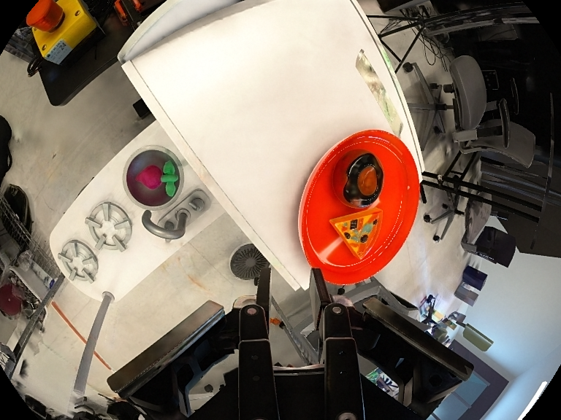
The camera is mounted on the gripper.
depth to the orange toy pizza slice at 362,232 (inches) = 9.2
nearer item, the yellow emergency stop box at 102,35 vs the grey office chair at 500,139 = yellow emergency stop box
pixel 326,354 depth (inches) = 2.6
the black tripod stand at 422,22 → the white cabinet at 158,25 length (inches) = 50.8
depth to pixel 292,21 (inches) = 6.1
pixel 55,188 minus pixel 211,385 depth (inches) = -28.8
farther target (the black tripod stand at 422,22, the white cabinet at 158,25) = black tripod stand
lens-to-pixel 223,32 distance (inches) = 5.5
